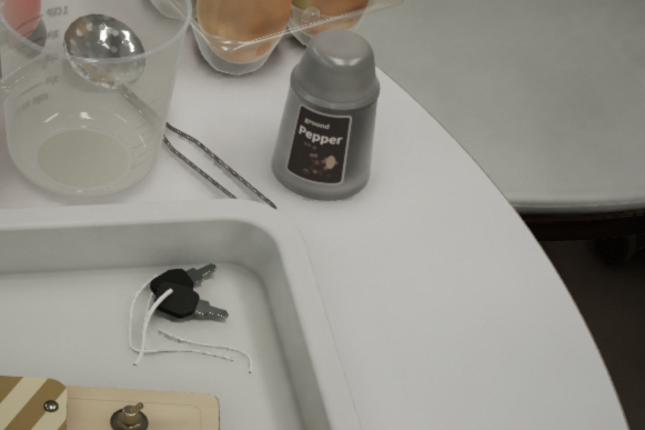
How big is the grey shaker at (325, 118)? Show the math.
Physical size: about 7.7 cm
Edge pixels: (316, 199), (336, 29)
Size in pixels = sqrt((336 - 316)^2 + (199 - 29)^2) = 171 px
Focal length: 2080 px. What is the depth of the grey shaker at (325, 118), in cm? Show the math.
Distance = focal length * physical size / size in pixels = 2080 * 7.7 / 171 = 93.7 cm
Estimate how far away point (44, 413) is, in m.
0.752
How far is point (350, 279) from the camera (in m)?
0.885
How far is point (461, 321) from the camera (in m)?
0.874
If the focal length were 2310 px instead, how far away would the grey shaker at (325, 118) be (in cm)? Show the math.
Distance = focal length * physical size / size in pixels = 2310 * 7.7 / 171 = 104.0 cm
